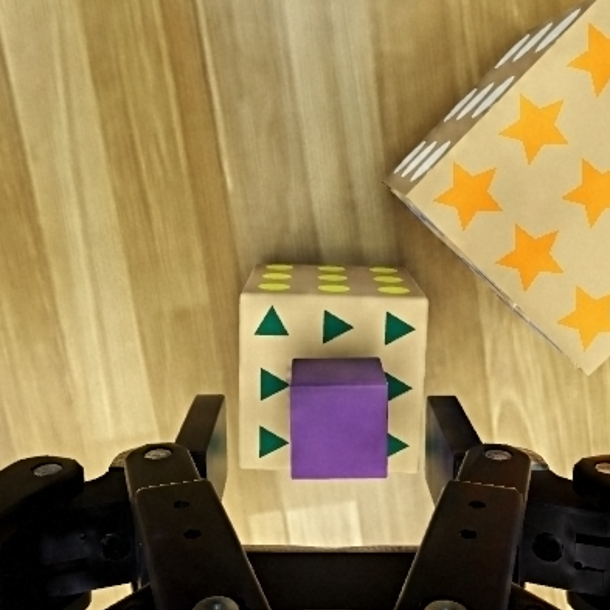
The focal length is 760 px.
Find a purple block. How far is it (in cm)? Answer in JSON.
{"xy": [350, 388], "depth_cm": 19.3}
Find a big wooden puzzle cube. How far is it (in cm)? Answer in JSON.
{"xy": [551, 218], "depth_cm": 19.5}
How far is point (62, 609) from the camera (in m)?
0.130
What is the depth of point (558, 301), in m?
0.199
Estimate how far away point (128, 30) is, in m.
0.252
